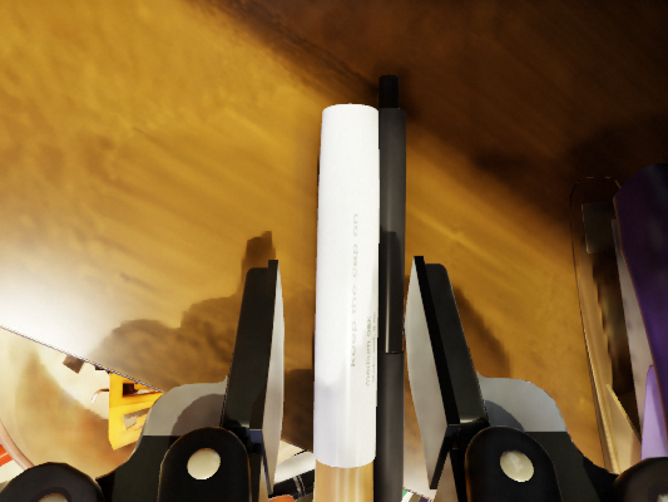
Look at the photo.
1. Tell me how far into the scene the surface at x=73, y=108 sits, measured from the camera. Use centimetres. Reply in plain English.
The distance from the camera to the surface at x=73, y=108 is 11.7 cm.
2. Tell me how far into the scene the white marker near x=349, y=251 sits, measured from the camera. Use centimetres. Reply in plain English.
The distance from the camera to the white marker near x=349, y=251 is 12.8 cm.
3. Tell me how far into the scene the surface at x=590, y=21 sits, measured from the camera. Use centimetres. Reply in plain English.
The distance from the camera to the surface at x=590, y=21 is 18.0 cm.
4. Tell me how far into the scene the surface at x=266, y=453 sits, measured from the camera. Use centimetres. Reply in plain English.
The distance from the camera to the surface at x=266, y=453 is 7.9 cm.
5. Tell me how far into the scene the surface at x=40, y=364 sits, measured from the camera. Use centimetres. Reply in plain English.
The distance from the camera to the surface at x=40, y=364 is 20.1 cm.
6. Tell me how far into the scene the surface at x=410, y=113 sits, measured from the camera. Use centimetres. Reply in plain English.
The distance from the camera to the surface at x=410, y=113 is 15.2 cm.
7. Measure the straight-line distance from the white marker near x=349, y=251 to the surface at x=73, y=108. Use centimetres. Reply in plain English.
The distance from the white marker near x=349, y=251 to the surface at x=73, y=108 is 7.4 cm.
8. depth check: the surface at x=322, y=237 vs the surface at x=578, y=438, which is farther
Reply in plain English.
Between the surface at x=322, y=237 and the surface at x=578, y=438, the more distant from the lens is the surface at x=578, y=438.
